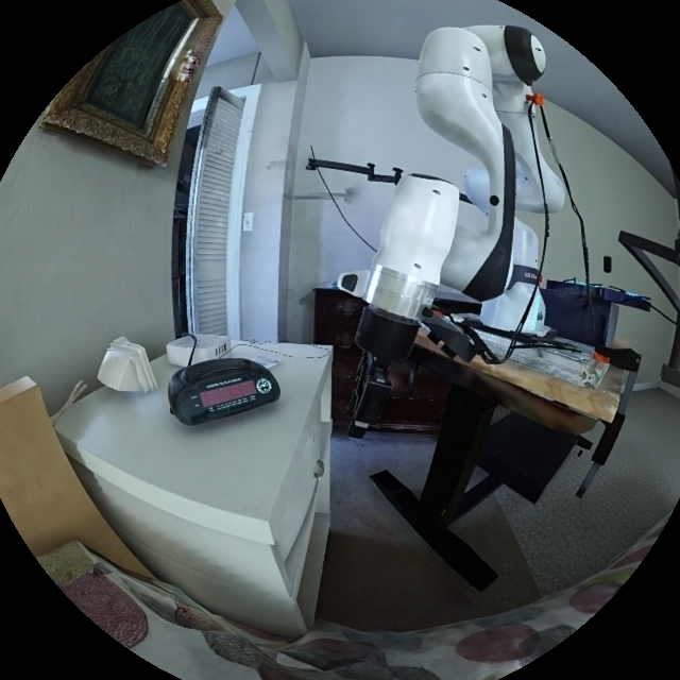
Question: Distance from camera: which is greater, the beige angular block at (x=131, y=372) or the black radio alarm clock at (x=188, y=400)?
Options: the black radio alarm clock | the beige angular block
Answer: the beige angular block

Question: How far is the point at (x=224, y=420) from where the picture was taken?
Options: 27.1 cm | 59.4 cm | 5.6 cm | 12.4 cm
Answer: 27.1 cm

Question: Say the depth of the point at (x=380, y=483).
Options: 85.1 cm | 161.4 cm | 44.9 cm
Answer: 85.1 cm

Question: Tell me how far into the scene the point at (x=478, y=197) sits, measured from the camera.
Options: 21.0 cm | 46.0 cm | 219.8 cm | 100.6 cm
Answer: 46.0 cm

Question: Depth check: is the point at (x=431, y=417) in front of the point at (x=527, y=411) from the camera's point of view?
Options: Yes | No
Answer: No

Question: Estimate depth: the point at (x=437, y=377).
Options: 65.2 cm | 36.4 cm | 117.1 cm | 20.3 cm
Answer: 117.1 cm

